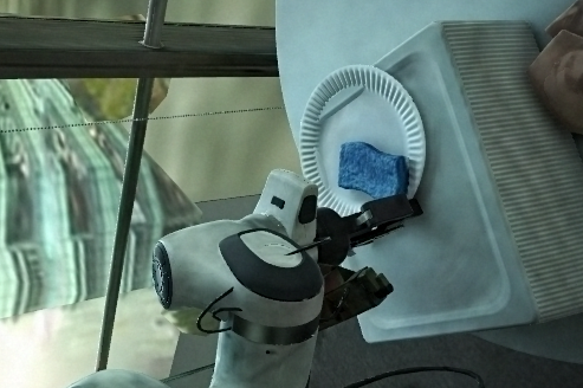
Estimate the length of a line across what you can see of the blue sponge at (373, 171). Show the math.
Physical size ≈ 5.8 cm
Edges: (366, 193), (380, 151)
Size in pixels = sqrt((380 - 366)^2 + (193 - 151)^2) = 44 px
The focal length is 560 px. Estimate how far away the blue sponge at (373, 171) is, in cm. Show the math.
Distance = focal length * physical size / size in pixels = 560 * 5.8 / 44 = 73.8 cm
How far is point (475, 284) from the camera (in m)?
0.651
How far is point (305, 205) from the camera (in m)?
0.598
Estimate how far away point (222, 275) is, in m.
0.521
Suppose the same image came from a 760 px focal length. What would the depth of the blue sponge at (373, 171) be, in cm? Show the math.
Distance = focal length * physical size / size in pixels = 760 * 5.8 / 44 = 100.2 cm
